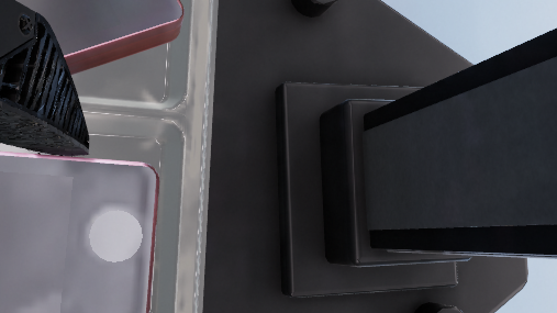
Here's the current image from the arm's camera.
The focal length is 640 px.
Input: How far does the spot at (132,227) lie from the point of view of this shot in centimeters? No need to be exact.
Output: 19 cm
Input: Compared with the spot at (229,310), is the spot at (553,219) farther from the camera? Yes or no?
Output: no
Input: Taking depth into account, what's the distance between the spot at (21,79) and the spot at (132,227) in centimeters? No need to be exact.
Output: 6 cm
